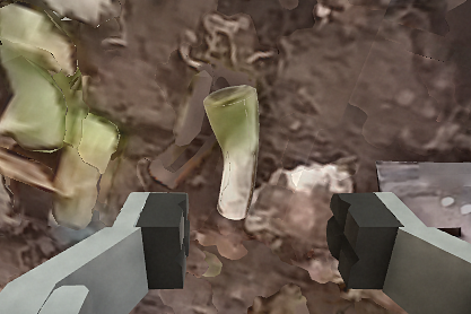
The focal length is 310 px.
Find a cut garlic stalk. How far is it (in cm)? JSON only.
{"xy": [234, 116], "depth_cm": 11.2}
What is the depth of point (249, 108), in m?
0.113
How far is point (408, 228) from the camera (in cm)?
6.6
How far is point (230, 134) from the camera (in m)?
0.116
